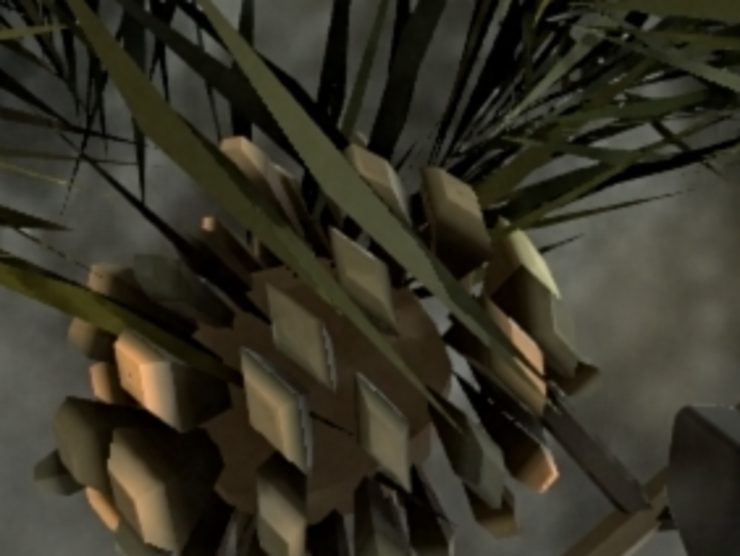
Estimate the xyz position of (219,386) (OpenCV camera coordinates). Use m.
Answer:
(-0.014, 0.010, 0.102)

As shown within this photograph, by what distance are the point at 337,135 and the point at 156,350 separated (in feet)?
0.088

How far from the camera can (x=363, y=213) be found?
0.302 feet

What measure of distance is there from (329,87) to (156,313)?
0.098ft

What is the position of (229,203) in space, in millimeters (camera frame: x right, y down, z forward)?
(-12, -6, 91)

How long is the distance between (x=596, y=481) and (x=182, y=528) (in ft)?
0.164

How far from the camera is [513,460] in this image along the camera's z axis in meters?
0.110

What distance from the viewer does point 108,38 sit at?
0.309 feet

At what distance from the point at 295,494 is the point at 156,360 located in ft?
0.056

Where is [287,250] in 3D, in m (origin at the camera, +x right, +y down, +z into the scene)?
(-0.007, -0.002, 0.090)

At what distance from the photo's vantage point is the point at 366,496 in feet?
0.338

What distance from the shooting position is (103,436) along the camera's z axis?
100 mm

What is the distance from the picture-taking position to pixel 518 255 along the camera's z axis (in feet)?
0.372

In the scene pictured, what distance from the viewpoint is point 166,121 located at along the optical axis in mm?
93

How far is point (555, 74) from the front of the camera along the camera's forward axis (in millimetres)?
98

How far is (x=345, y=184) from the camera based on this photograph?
92 mm
